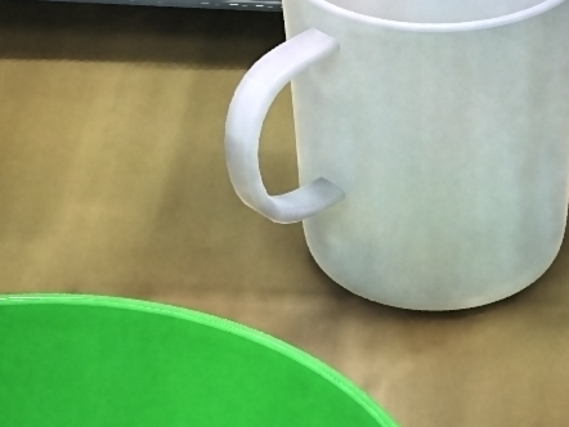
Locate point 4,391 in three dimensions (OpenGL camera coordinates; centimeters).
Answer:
(-5.5, -3.5, -49.7)

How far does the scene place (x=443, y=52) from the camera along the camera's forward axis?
1.814 ft

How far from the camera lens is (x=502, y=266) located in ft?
1.95

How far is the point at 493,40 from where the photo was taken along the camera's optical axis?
55.3cm

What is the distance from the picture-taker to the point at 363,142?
22.59 inches

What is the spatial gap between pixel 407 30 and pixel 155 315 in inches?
3.95

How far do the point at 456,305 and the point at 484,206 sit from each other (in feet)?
0.10

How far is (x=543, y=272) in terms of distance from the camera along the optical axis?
608 mm

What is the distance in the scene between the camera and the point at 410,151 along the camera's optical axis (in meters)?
0.57

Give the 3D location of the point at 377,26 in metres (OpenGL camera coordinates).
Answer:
(0.020, 0.041, -0.552)

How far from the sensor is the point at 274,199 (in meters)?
0.58

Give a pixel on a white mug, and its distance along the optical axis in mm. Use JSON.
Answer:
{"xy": [485, 121], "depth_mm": 566}

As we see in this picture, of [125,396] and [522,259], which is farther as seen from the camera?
[522,259]

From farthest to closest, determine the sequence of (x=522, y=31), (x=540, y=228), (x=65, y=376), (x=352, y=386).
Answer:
1. (x=540, y=228)
2. (x=522, y=31)
3. (x=65, y=376)
4. (x=352, y=386)

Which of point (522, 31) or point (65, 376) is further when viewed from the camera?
point (522, 31)

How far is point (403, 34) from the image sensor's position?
21.70 inches
